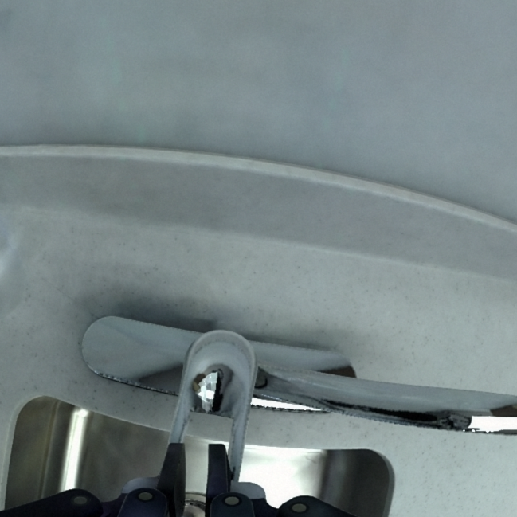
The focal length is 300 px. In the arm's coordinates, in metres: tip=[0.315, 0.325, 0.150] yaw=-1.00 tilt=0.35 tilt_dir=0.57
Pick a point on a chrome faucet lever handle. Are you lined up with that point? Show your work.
Chrome faucet lever handle: at (221, 364)
Going straight down, the gripper lands at: (206, 430)
Gap right in the picture ≈ 0.011 m
Gap up in the picture ≈ 0.049 m
Picture right, in the arm's axes = (cos(yaw), sin(yaw)) = (cos(-1.00), sin(-1.00)) = (0.540, -0.841)
Picture up, in the arm's axes = (-sin(yaw), cos(yaw)) = (0.841, 0.540)
Move = gap right × picture right + gap up × picture up = 0.011 × (0.540, -0.841) + 0.049 × (0.841, 0.540) = (0.047, 0.017) m
Goal = tip + move = (0.315, 0.325) + (0.047, 0.017) = (0.362, 0.342) m
Distance to move = √(0.047² + 0.017²) = 0.050 m
Lined up (within 0.02 m)? 0.050 ≥ 0.02, so no
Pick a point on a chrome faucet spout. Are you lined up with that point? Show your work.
Chrome faucet spout: at (416, 409)
Going straight down, the gripper lands at: (206, 430)
Gap right in the picture ≈ 0.121 m
Gap up in the picture ≈ 0.010 m
Picture right, in the arm's axes = (cos(yaw), sin(yaw)) = (cos(-1.00), sin(-1.00)) = (0.540, -0.841)
Picture up, in the arm's axes = (-sin(yaw), cos(yaw)) = (0.841, 0.540)
Move = gap right × picture right + gap up × picture up = 0.121 × (0.540, -0.841) + 0.010 × (0.841, 0.540) = (0.074, -0.096) m
Goal = tip + move = (0.315, 0.325) + (0.074, -0.096) = (0.389, 0.229) m
Distance to move = √(0.074² + (-0.096)²) = 0.121 m
Lined up (within 0.02 m)? 0.121 ≥ 0.02, so no
